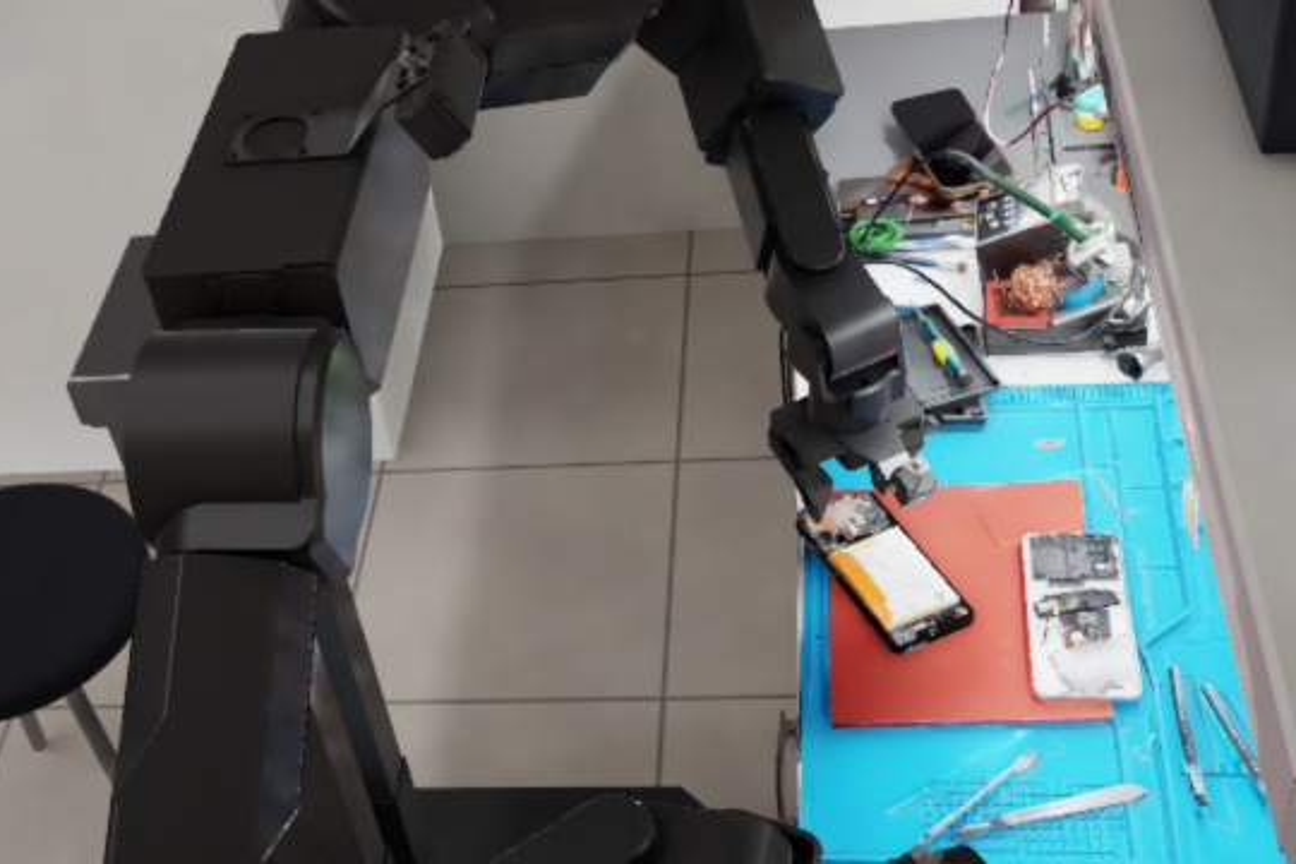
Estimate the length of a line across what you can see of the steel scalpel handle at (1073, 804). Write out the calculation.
True span ≈ 13.3 cm
Edge pixels: (957, 831), (1144, 789)
Apparent span = √((1144 − 957)² + (831 − 789)²) = 192 px
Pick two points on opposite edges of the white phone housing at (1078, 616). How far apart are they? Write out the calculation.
True span ≈ 7.4 cm
Edge pixels: (1029, 620), (1130, 612)
Apparent span = √((1130 − 1029)² + (620 − 612)²) = 101 px
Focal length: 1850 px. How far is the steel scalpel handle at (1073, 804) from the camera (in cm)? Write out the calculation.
Distance = focal length × true span ÷ apparent span = 1850 × 13.3 ÷ 192 = 128.2 cm
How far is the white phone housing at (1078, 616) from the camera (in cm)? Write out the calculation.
Distance = focal length × true span ÷ apparent span = 1850 × 7.4 ÷ 101 = 135.5 cm
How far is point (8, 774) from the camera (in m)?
2.473
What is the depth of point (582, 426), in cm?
282.4
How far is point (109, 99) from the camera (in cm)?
243.2
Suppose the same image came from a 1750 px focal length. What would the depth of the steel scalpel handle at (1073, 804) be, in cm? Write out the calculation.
Distance = focal length × true span ÷ apparent span = 1750 × 13.3 ÷ 192 = 121.2 cm
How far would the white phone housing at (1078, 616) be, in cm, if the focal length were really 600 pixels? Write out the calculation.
Distance = focal length × true span ÷ apparent span = 600 × 7.4 ÷ 101 = 44.0 cm
